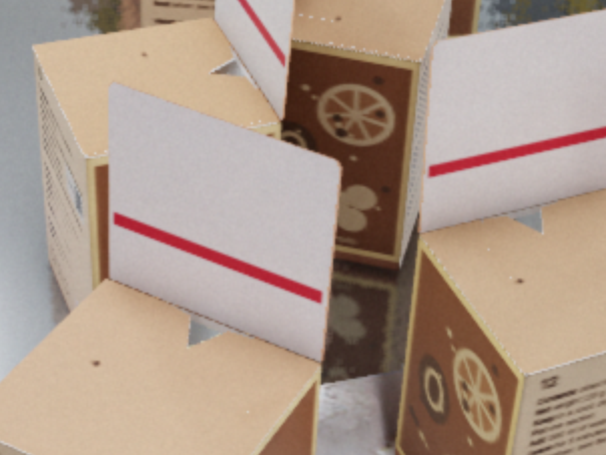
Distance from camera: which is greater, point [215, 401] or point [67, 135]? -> point [67, 135]
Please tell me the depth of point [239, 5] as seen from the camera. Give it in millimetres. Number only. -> 557
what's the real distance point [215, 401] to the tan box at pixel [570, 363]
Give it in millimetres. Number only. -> 104
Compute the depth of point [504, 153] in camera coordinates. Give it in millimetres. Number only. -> 486
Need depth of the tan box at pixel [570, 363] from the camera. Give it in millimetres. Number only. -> 446
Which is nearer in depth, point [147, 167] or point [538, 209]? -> point [147, 167]
